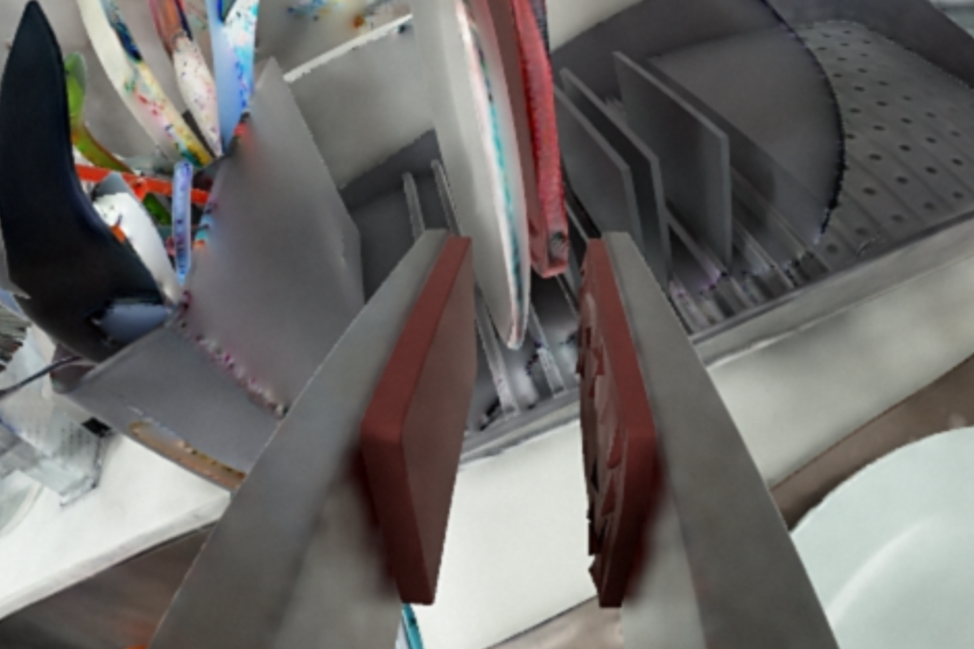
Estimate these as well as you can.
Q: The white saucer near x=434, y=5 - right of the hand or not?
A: no
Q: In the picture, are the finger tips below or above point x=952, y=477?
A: above
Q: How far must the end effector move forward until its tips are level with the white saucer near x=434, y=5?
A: 17.6 centimetres
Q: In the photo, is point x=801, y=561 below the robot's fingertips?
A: yes
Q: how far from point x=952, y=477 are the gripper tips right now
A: 15.0 centimetres
